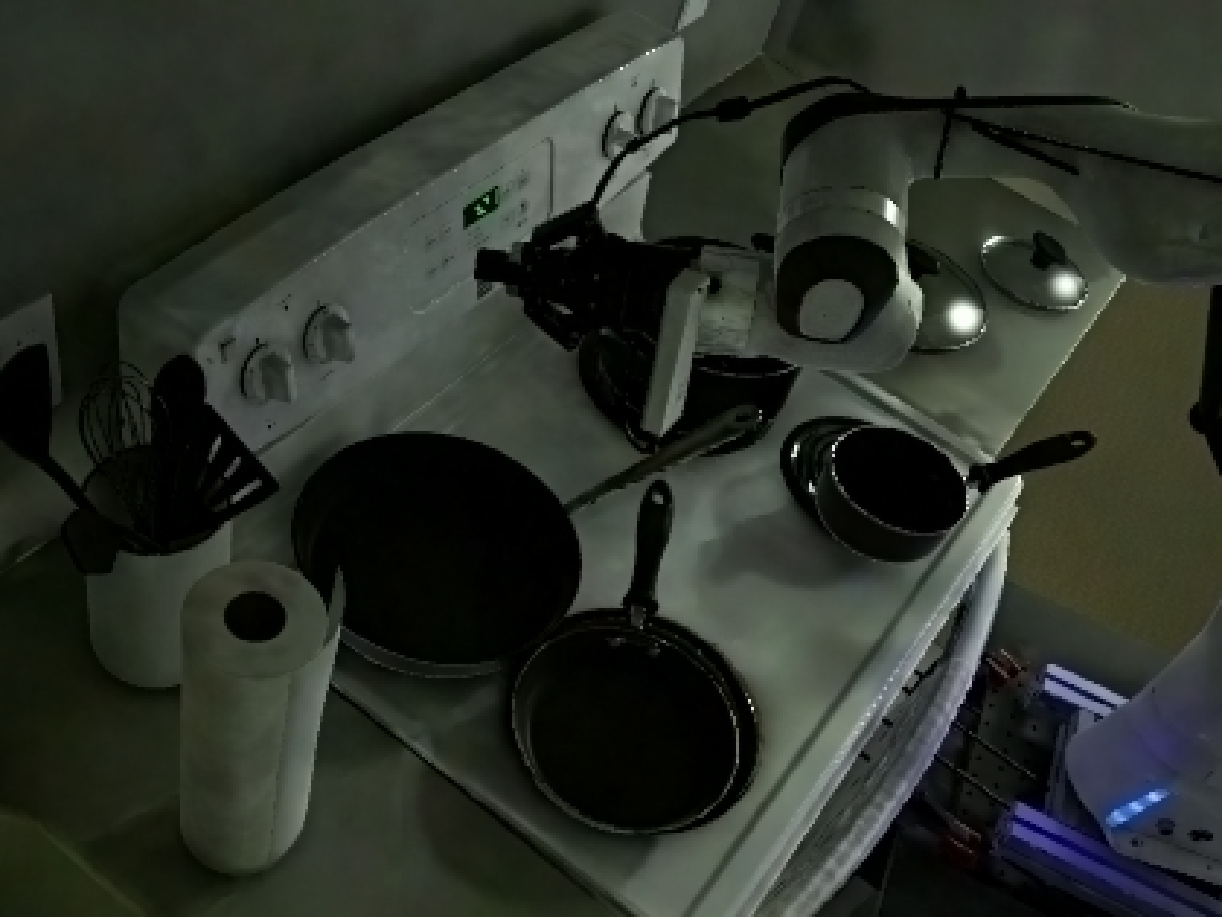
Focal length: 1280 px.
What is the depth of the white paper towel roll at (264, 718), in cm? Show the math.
Actual span ≈ 9.4 cm
Edge pixels: (180, 713), (319, 722)
Span in the image = √((319 - 180)² + (722 - 713)²) = 139 px
Depth = focal length · actual span / span in the image = 1280 · 9.4 / 139 = 86.6 cm
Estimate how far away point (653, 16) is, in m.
1.573
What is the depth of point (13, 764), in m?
1.031
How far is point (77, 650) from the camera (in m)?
1.107
